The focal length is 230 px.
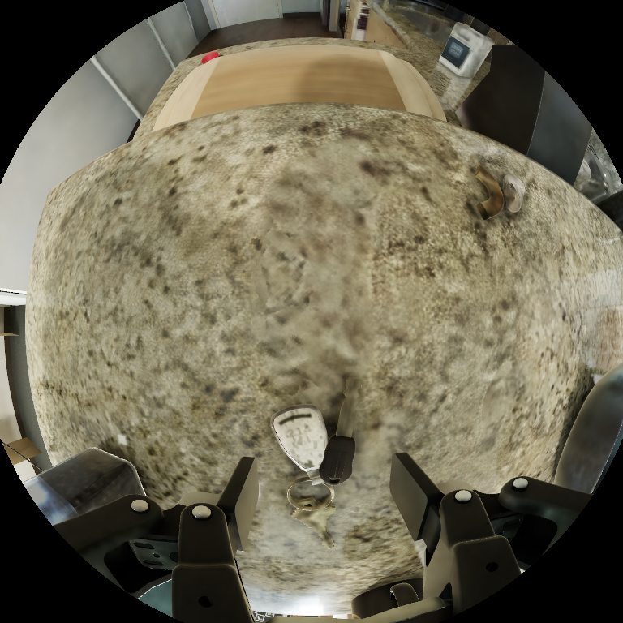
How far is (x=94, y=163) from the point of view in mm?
114

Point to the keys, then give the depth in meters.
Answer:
(291, 433), 0.100 meters

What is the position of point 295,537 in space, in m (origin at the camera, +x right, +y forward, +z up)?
(-0.010, 0.100, -0.147)

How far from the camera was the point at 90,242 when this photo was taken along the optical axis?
0.11 meters

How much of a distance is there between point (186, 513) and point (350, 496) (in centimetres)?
10.1

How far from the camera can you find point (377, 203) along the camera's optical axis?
0.358 ft

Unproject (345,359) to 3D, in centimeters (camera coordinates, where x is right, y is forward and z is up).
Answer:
(1.6, 10.5, -2.2)

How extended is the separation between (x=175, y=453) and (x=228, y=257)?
118 millimetres

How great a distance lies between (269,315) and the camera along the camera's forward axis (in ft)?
0.35

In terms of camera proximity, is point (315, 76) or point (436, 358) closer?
point (436, 358)

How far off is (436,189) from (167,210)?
0.16 meters

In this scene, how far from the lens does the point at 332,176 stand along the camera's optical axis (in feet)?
0.36

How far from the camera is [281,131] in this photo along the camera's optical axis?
4.41 inches

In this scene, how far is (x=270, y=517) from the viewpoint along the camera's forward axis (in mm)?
101

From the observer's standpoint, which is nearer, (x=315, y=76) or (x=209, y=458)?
(x=209, y=458)

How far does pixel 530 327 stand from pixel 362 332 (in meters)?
0.12

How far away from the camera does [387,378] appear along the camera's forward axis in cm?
10.5
